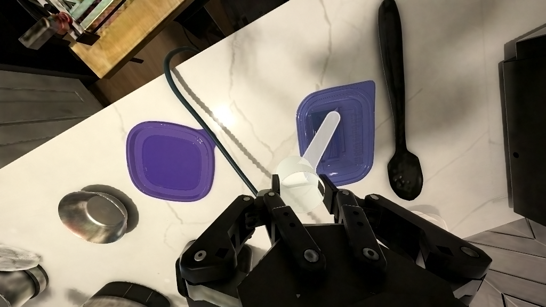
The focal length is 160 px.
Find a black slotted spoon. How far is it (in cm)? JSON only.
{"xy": [405, 168], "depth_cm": 34.3}
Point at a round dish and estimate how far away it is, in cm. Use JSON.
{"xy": [89, 217], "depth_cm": 37.1}
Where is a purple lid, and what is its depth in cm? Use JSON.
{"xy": [159, 153], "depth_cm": 32.5}
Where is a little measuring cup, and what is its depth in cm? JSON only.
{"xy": [296, 170], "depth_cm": 14.5}
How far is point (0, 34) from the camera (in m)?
0.71
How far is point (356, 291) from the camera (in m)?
0.06
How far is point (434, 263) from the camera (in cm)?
7.3
